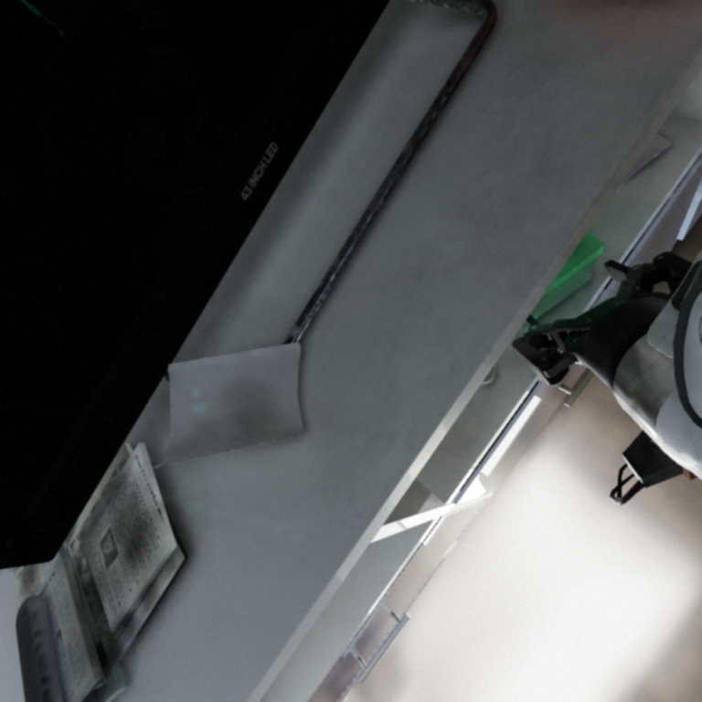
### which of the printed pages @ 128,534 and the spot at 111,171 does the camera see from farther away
The printed pages @ 128,534

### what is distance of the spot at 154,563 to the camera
34.8 cm

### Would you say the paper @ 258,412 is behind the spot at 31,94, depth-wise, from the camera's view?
Yes

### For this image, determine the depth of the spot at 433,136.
33.2 cm

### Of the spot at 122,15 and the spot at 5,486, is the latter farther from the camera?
Yes

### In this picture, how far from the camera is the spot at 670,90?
24.0 cm

